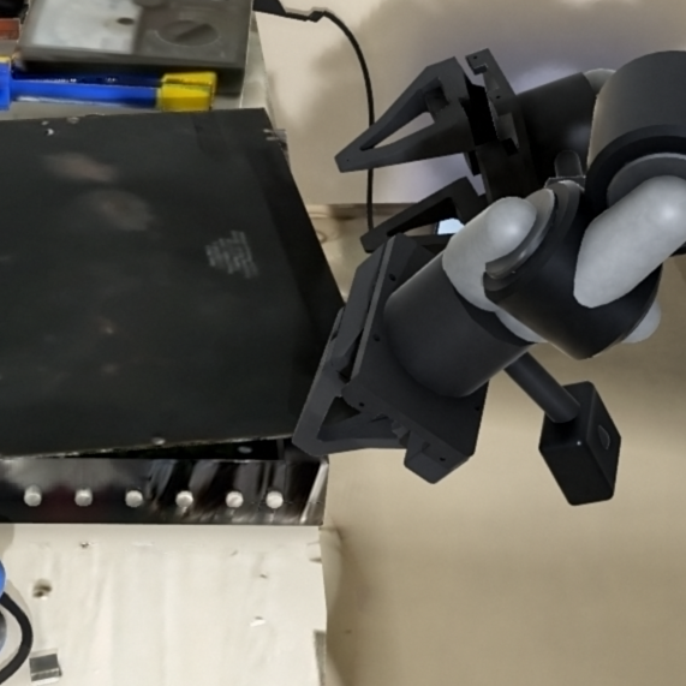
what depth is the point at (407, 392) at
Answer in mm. Roughly 872 mm.
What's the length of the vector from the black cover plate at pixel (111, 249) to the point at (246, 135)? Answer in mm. Roughly 157 mm.
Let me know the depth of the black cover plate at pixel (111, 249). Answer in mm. Roughly 1134 mm.
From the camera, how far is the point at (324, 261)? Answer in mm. Roughly 1142 mm.
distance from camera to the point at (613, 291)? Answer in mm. Roughly 789 mm.
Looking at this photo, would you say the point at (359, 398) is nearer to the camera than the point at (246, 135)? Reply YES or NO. YES.
